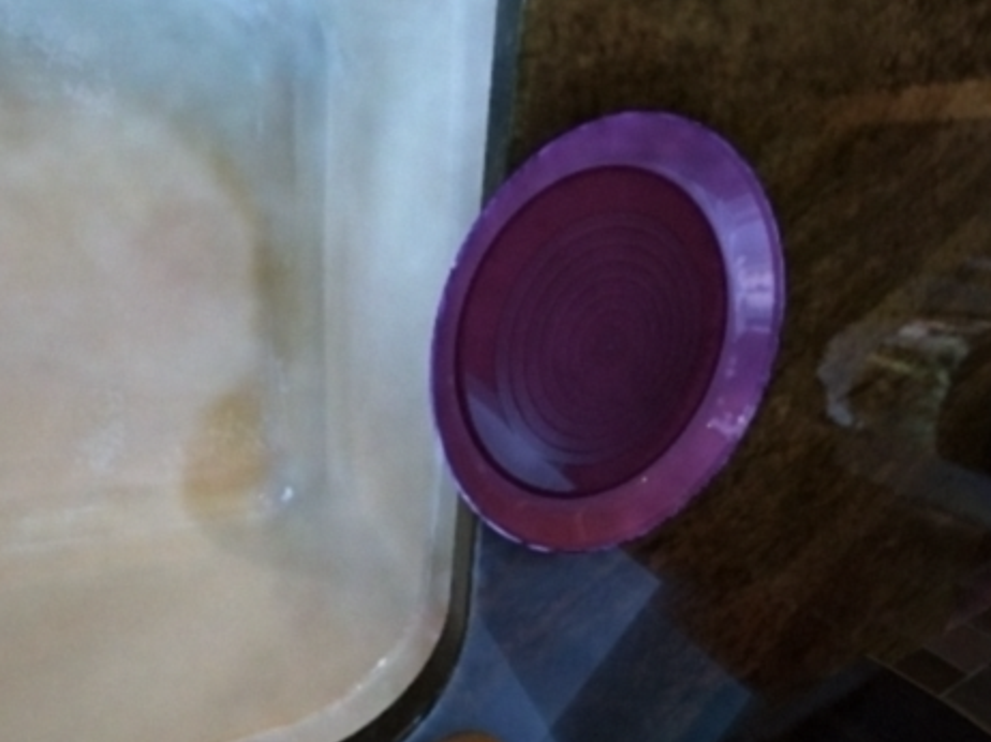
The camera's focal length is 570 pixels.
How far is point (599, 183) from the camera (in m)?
0.23
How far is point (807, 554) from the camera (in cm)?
42.5
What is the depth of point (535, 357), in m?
0.24
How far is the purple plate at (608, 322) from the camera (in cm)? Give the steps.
Real span ≈ 18.7 cm
Edges: (522, 544), (691, 120)
Span in pixels = √((691 − 522)² + (544 − 120)²) = 456 px
Depth = focal length × real span / span in pixels = 570 × 18.7 / 456 = 23.4 cm
